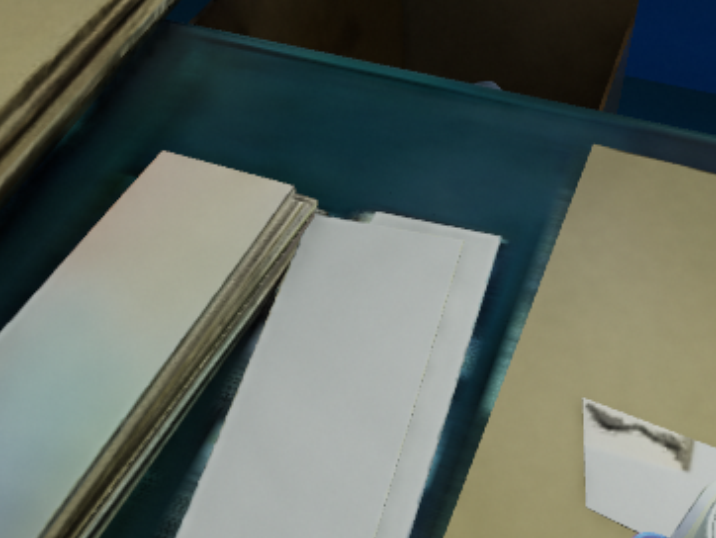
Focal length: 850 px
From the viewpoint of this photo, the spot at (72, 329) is 16.8 inches away.
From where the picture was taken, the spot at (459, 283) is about 17.9 inches away.
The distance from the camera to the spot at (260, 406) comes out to 16.1 inches.
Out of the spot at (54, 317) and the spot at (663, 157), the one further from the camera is the spot at (663, 157).
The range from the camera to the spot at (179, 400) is 16.2 inches.
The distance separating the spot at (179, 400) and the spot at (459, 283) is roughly 6.1 inches.
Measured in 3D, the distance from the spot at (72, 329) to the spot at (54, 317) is 0.5 inches.
